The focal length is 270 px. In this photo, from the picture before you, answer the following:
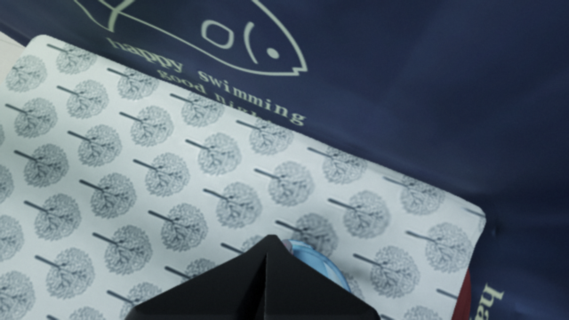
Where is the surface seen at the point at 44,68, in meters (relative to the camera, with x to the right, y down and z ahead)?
(-0.301, -0.114, 0.336)

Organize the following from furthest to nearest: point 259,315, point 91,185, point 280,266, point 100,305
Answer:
1. point 91,185
2. point 100,305
3. point 259,315
4. point 280,266

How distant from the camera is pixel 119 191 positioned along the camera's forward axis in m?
0.301

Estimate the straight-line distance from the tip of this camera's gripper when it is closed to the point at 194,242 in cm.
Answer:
19.9

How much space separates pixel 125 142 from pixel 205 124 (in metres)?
0.095

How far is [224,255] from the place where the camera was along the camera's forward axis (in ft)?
0.936

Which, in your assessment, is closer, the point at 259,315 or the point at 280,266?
the point at 280,266

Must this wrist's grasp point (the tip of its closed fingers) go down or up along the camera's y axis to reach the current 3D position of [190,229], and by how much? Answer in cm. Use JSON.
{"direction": "down", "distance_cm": 3.7}

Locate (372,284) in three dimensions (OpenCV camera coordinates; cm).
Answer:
(9.1, 12.8, 27.8)

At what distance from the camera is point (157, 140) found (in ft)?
1.030

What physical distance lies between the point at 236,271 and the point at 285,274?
12 millimetres

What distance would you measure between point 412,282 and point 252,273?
10.81 inches

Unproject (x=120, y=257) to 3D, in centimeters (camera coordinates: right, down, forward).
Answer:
(-17.5, 10.4, 28.6)

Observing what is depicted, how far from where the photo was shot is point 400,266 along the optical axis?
28.1 cm

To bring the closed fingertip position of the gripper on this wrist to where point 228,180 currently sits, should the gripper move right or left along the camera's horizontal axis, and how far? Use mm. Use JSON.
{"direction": "left", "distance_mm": 58}

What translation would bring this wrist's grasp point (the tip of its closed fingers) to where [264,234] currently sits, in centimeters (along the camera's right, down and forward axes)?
(-1.6, 4.1, 17.0)

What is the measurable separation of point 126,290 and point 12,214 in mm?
157

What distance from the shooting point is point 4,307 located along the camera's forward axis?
0.907 ft

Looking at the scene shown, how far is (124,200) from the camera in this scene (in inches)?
11.77

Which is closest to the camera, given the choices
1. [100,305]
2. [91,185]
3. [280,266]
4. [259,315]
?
[280,266]

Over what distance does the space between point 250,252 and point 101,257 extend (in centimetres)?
28.4

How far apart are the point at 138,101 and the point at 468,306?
427mm

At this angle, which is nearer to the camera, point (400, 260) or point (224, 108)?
point (400, 260)

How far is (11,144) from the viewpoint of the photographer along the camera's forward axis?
315 mm

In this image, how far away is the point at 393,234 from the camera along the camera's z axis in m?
0.288

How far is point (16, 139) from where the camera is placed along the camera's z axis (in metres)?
0.316

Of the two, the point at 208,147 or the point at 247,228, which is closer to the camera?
the point at 247,228
